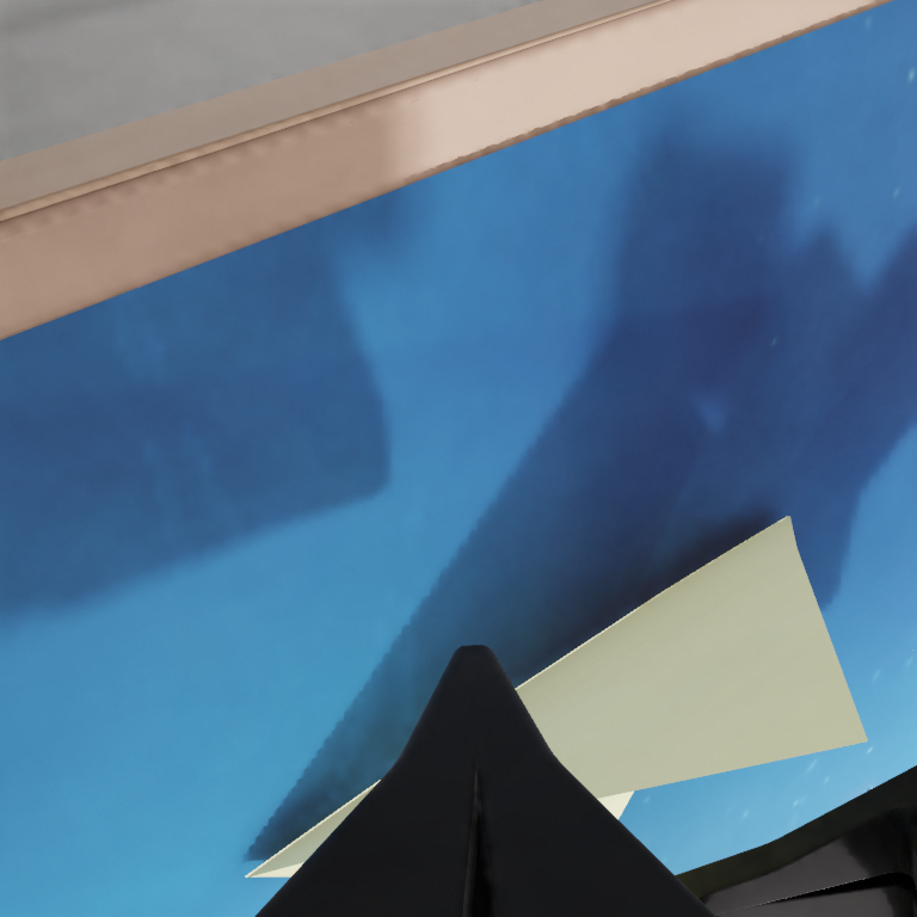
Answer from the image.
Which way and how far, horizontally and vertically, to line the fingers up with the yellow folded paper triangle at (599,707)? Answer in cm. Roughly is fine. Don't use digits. Right two centimetres, then down three centimetres
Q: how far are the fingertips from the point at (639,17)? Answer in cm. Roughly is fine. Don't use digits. Ten centimetres
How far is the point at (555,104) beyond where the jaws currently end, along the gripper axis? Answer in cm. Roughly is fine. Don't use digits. Five centimetres
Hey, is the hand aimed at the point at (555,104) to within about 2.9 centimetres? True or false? False
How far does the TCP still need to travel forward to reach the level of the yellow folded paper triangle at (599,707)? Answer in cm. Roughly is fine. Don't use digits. Three centimetres
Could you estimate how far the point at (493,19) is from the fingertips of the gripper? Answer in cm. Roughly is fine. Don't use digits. Eleven centimetres
